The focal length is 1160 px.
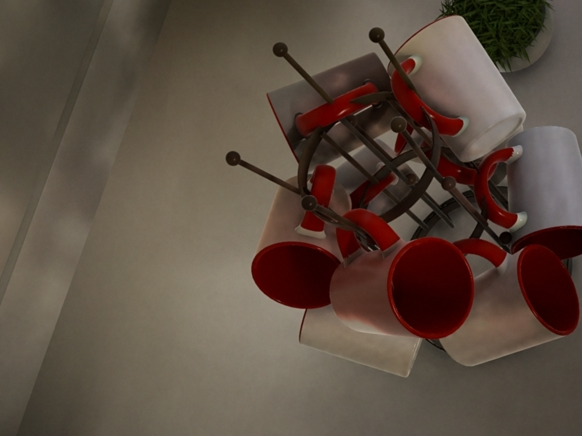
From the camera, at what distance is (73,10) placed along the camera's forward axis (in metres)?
1.51

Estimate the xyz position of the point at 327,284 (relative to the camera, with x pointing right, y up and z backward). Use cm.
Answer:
(3.4, -6.2, -107.6)

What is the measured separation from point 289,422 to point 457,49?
494 mm

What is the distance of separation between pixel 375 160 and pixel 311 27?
38.0 cm

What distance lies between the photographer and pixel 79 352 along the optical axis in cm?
148.0

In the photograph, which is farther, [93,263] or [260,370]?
[93,263]

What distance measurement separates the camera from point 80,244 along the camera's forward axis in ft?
5.05

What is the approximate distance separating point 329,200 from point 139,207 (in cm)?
56.3

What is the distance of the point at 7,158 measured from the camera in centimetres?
144.4

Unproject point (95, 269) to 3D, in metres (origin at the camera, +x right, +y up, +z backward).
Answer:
(-0.256, -0.068, -1.518)

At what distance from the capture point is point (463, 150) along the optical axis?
100.3 centimetres

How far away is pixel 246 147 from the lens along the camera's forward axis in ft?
4.81

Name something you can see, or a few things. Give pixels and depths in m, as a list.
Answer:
- mug tree [309,151]: 1.022 m

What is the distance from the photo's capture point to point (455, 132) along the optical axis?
3.254 ft

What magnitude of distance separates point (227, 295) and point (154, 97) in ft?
1.10

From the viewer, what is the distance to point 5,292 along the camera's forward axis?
1443mm

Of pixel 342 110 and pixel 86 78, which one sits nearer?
pixel 342 110
